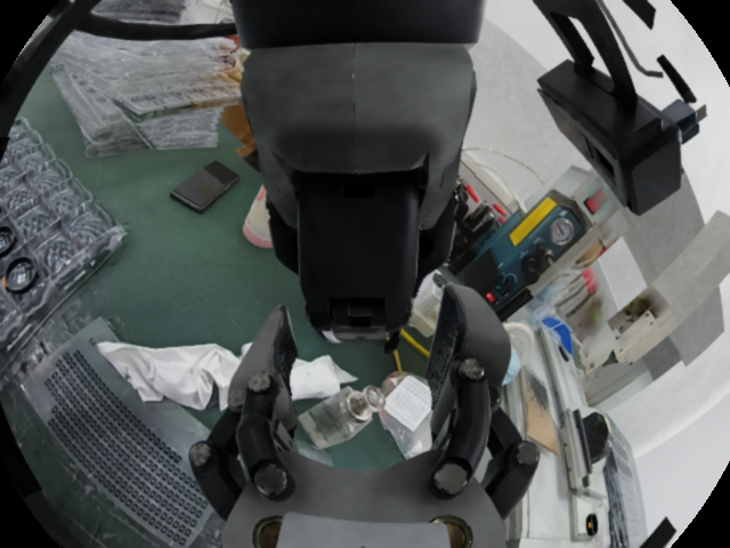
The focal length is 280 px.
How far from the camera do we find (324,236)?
0.170 feet

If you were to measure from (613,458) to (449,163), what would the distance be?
33.02 inches

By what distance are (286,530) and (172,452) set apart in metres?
0.246

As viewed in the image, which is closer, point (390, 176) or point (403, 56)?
point (403, 56)

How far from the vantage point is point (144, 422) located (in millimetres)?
188

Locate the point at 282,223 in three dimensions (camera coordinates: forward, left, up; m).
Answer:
(0.069, 0.021, 0.013)

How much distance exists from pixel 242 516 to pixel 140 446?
242mm

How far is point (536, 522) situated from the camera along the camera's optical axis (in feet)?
0.654

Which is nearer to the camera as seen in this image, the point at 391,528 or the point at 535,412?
the point at 391,528

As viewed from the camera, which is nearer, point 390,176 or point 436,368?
point 390,176

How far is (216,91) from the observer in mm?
441

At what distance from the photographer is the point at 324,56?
32 millimetres

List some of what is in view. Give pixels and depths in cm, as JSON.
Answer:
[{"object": "clear tray", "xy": [112, 90], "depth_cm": 25.1}, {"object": "white cloth", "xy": [175, 377], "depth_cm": 22.9}]

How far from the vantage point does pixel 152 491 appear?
0.149 m

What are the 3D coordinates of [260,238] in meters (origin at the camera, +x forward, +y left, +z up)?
(0.430, 0.167, 0.058)

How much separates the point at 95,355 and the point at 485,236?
93.1 cm

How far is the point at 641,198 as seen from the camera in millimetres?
62

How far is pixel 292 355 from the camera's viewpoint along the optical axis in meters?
0.117
